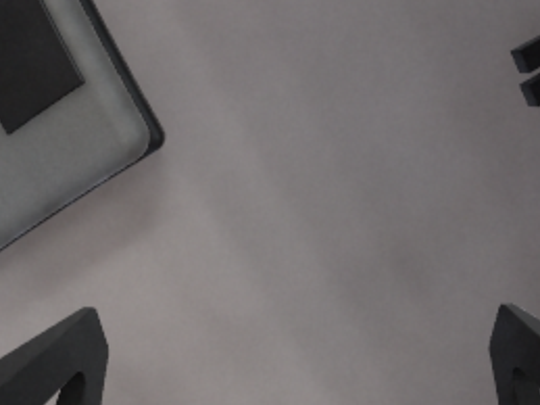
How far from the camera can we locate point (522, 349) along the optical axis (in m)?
0.093

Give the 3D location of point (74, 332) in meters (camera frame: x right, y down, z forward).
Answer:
(-0.040, 0.026, 0.100)

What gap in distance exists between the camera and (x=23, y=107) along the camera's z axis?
730mm

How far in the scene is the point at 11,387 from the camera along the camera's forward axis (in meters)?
0.076

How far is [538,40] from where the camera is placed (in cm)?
88.1

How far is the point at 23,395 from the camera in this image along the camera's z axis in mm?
79

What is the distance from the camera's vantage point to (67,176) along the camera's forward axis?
76.4cm

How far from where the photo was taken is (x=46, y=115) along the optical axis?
0.742 m

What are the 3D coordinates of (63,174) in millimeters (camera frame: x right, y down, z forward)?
(-313, -42, 763)

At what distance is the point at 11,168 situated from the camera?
755 millimetres

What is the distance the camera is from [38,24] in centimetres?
70.5
